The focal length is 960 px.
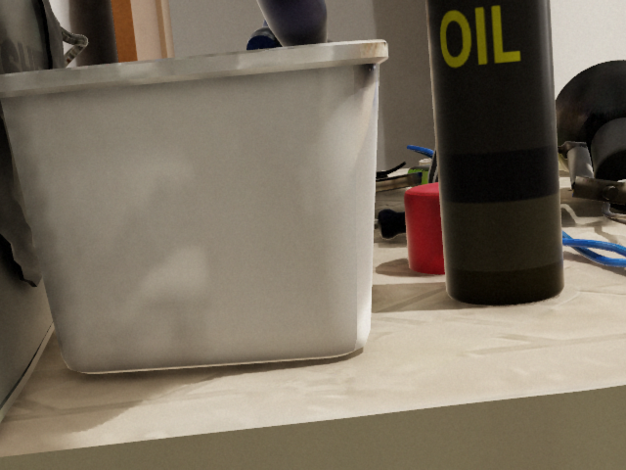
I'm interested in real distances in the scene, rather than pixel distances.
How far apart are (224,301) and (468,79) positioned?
0.141m

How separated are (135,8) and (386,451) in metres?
1.597

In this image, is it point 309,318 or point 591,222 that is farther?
point 591,222

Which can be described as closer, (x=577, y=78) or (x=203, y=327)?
(x=203, y=327)

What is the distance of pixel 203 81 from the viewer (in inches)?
12.99

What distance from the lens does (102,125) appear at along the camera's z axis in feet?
1.104

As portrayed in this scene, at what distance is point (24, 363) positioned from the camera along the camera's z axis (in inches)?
14.64

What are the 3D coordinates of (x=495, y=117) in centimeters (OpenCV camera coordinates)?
(7.6, -4.9, 40.0)

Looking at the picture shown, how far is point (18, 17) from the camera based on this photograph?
44.3 cm

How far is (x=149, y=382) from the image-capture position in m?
0.354

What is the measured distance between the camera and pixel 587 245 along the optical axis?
1.590ft

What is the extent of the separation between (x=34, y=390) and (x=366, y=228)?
137 millimetres

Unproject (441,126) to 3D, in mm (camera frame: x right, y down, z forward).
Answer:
(56, -47, 417)

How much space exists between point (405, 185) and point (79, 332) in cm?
49.3

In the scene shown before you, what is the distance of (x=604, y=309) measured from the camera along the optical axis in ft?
1.292

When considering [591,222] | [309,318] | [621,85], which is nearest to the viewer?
[309,318]

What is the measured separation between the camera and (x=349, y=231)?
346 mm

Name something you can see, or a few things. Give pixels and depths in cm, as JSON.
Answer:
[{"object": "white plastic tub", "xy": [278, 175], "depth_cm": 33.8}, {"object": "spray can", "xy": [517, 247], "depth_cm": 40.8}, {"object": "black lamp", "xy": [603, 122], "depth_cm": 65.9}]
